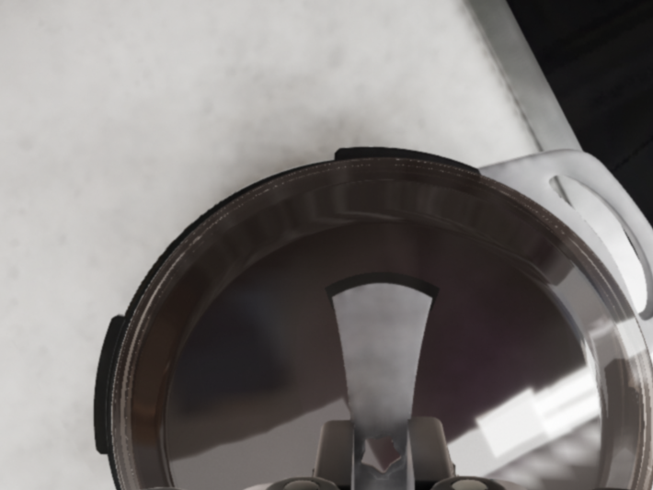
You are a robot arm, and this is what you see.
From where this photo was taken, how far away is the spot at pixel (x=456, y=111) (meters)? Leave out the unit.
0.275
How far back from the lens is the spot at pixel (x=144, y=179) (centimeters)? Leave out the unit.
28.0
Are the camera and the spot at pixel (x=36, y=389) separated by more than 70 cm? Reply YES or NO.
NO
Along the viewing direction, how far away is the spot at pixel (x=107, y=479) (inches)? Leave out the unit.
11.5
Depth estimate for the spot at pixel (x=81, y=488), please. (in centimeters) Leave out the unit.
29.2
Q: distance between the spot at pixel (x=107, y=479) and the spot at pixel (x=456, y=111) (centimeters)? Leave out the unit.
15.2
